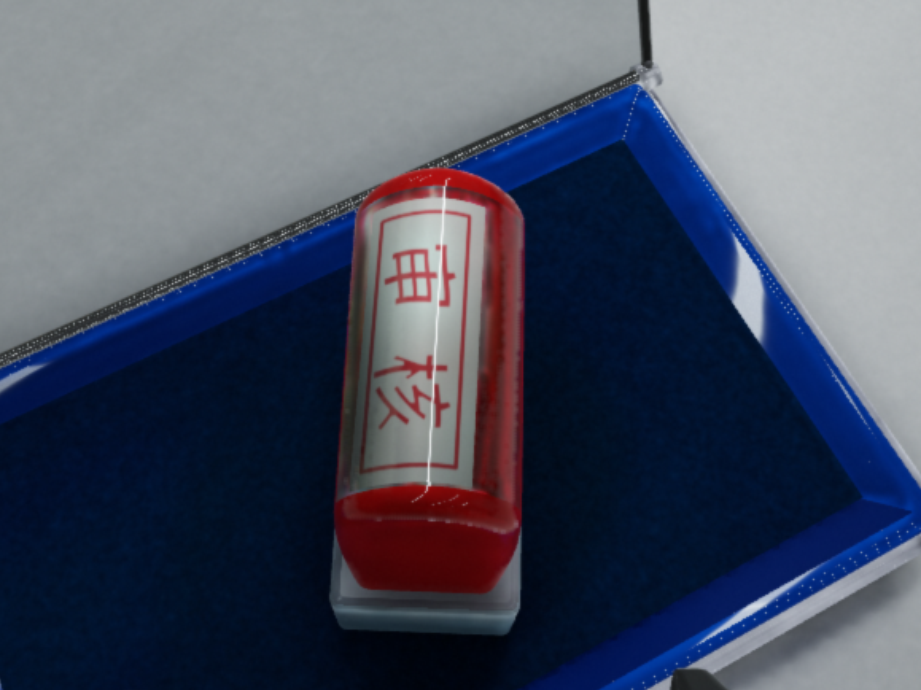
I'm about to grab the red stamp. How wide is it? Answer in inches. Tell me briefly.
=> Close to 0.8 inches.
